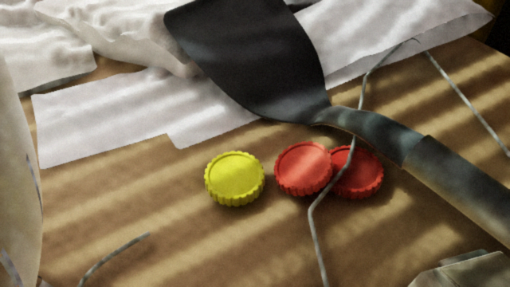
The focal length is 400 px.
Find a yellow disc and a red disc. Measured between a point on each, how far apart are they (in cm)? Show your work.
Yellow disc: pixel (237, 172), depth ≈ 21.5 cm
Red disc: pixel (311, 164), depth ≈ 21.2 cm
Gap across the image ≈ 4.0 cm
Depth gap = 21.5 − 21.2 = 0.3 cm
Total distance = √(gap across the image² + depth gap²) = √(4.0² + 0.3²) = 4.0 cm
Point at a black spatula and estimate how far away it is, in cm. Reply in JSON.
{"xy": [230, 41], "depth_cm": 27.6}
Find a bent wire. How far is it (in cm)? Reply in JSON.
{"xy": [319, 259], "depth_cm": 17.8}
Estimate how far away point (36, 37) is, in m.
0.310
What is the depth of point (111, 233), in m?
0.198
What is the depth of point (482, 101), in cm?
26.2
